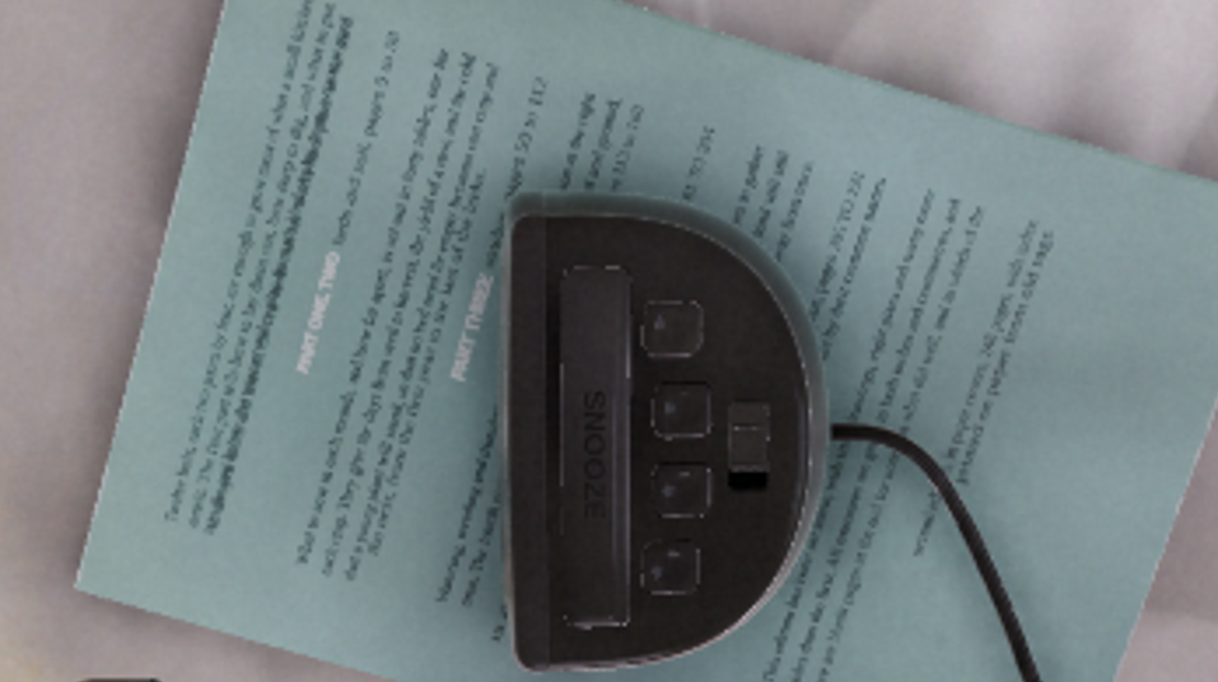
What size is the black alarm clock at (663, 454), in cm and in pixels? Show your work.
Physical size ≈ 9.2 cm
Endpoints: (663, 195), (663, 661)
Size in the image = 661 − 195 = 466 px
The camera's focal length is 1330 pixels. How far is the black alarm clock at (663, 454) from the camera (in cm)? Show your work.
Distance from the camera = focal length × physical size / size in the image = 1330 × 9.2 / 466 = 26.3 cm
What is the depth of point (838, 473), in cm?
30.0
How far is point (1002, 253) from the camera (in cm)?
29.4
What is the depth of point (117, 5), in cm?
30.6
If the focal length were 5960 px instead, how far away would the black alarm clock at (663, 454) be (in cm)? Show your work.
Distance from the camera = focal length × physical size / size in the image = 5960 × 9.2 / 466 = 117.7 cm
